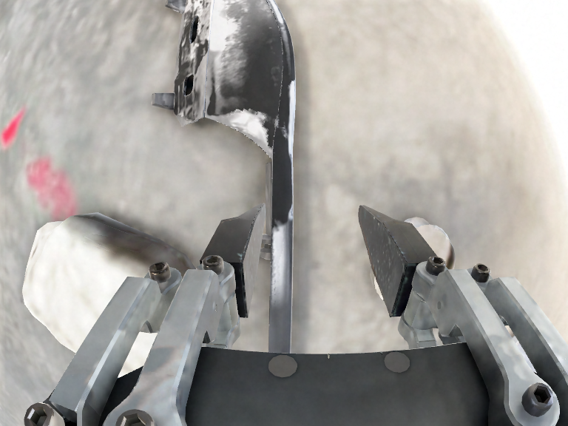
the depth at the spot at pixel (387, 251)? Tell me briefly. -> Roughly 8.7 cm from the viewpoint.
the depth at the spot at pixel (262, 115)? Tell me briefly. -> Roughly 17.4 cm from the viewpoint.
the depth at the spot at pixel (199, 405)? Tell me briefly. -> Roughly 3.3 cm from the viewpoint.
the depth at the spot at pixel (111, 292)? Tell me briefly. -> Roughly 15.7 cm from the viewpoint.
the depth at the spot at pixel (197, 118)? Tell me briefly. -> Roughly 16.9 cm from the viewpoint.
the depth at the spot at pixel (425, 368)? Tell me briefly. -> Roughly 3.9 cm from the viewpoint.
